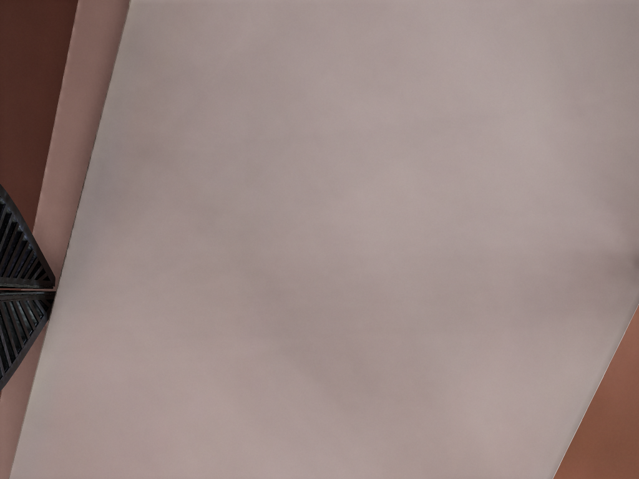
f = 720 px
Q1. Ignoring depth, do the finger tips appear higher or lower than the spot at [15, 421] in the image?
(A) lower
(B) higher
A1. B

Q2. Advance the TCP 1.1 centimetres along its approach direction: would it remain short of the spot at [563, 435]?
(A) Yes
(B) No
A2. A

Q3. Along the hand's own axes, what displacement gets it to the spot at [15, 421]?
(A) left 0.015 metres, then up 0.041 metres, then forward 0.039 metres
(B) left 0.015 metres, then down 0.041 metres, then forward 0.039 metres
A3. B

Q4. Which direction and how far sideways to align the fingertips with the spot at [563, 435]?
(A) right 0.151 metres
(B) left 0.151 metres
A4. A

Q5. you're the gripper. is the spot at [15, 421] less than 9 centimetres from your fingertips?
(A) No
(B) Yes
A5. B

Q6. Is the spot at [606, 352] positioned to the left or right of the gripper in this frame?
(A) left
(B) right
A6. B

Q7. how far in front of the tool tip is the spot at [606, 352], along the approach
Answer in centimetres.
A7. 1.4 centimetres.

